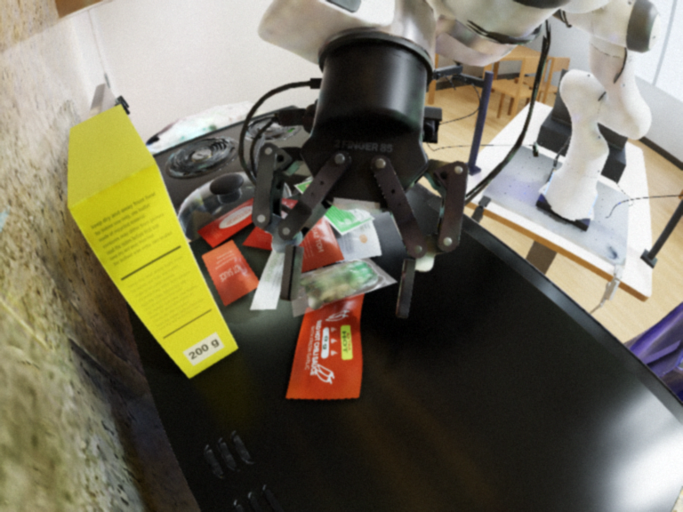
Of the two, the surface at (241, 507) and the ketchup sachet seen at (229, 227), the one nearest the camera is the surface at (241, 507).
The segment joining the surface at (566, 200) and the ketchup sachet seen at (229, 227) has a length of 34 inches.
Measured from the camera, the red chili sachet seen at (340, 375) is 9 inches away.
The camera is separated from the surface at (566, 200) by 31 inches.
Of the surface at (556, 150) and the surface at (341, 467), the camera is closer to the surface at (341, 467).
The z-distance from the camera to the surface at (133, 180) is 5 inches.
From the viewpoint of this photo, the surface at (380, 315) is 10 inches away.
